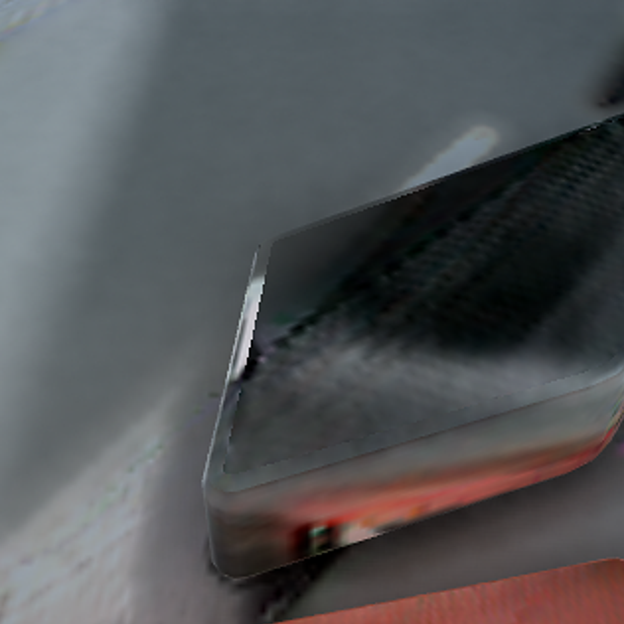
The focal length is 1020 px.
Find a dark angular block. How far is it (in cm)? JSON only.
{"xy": [472, 391], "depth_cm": 14.8}
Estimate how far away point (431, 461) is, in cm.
14.7
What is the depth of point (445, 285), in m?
0.164
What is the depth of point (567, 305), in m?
0.162
